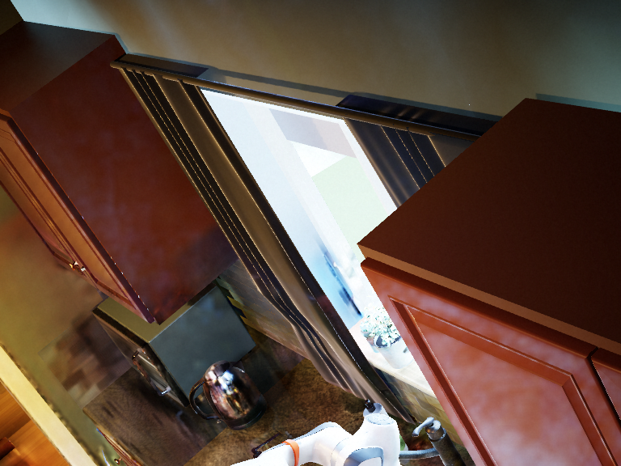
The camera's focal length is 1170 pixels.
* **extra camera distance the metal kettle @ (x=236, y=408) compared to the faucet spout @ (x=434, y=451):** 2.4 ft
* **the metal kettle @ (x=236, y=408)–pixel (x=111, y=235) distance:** 2.4 ft
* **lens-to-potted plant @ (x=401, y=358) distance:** 10.4 ft
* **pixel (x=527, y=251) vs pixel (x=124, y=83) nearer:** pixel (x=527, y=251)
